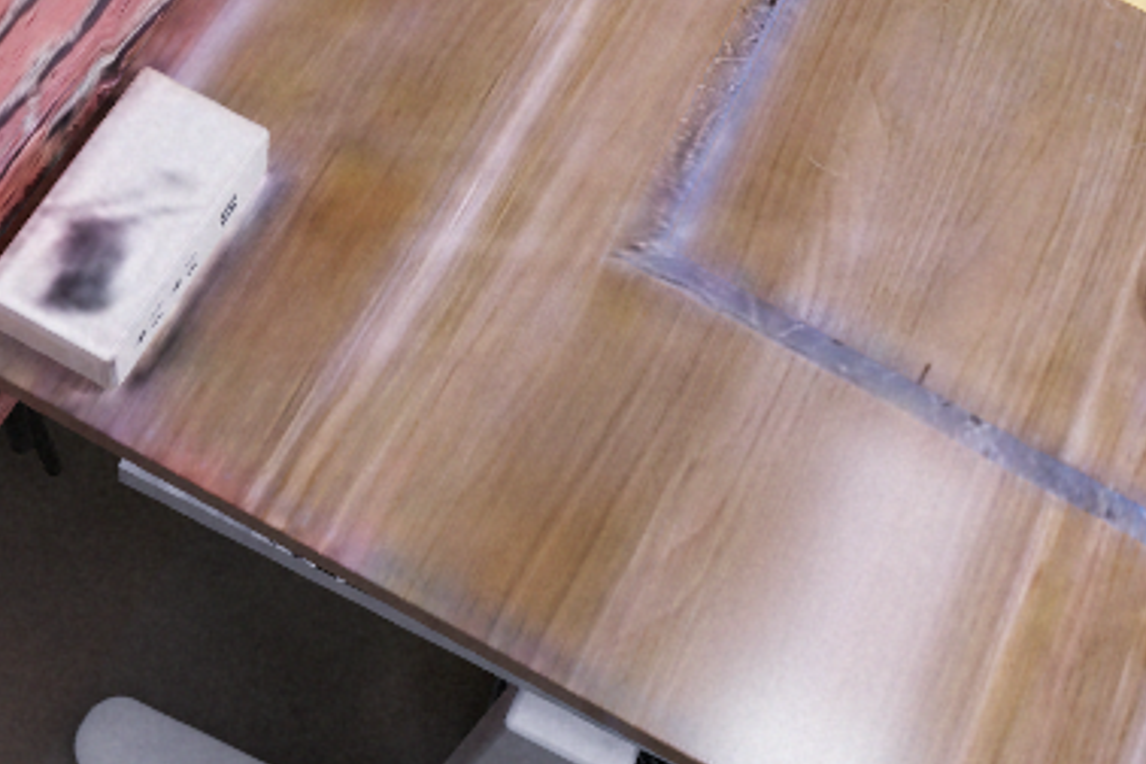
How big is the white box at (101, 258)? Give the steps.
Physical size: about 14.4 cm
Opposite edges: (38, 351), (210, 100)
Size in the image = sqrt((210 - 38)^2 + (351 - 100)^2) = 304 px
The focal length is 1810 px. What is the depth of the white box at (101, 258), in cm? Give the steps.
Depth = focal length * physical size / size in the image = 1810 * 14.4 / 304 = 85.7 cm
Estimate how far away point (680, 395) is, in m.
0.92
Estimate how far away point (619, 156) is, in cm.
97.5
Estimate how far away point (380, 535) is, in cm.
85.5
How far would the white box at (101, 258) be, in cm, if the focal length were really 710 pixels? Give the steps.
Depth = focal length * physical size / size in the image = 710 * 14.4 / 304 = 33.6 cm
